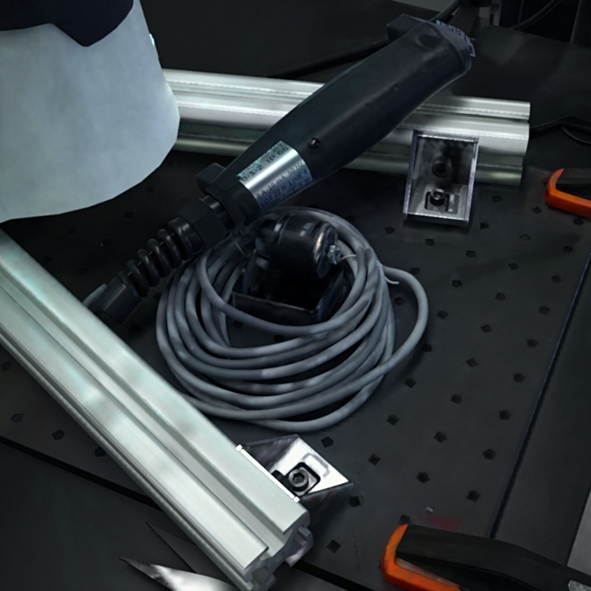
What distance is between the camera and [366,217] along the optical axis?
1.947ft

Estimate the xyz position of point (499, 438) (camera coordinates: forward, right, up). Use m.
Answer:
(0.486, 0.102, -0.072)

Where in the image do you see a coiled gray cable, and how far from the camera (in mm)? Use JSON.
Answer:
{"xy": [184, 318], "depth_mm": 516}

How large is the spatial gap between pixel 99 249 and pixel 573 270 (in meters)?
0.278

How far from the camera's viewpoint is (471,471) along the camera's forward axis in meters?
0.474

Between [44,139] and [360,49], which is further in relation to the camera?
[360,49]

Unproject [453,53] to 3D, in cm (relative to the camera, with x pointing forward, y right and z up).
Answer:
(57.2, 9.3, 14.2)

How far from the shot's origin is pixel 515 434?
1.599 ft

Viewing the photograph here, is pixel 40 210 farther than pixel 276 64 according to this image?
No

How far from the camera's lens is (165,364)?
52.4 centimetres

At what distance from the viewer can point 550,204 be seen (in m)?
0.591

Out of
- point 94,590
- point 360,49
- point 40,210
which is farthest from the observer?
point 360,49

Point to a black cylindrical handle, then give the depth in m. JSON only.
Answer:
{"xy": [399, 66], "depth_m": 0.567}

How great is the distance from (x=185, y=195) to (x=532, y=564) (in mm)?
318

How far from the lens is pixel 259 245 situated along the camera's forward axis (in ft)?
1.784

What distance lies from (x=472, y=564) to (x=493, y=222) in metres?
0.240

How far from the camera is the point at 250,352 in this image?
0.498 metres

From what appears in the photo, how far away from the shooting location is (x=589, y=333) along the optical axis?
0.543 meters
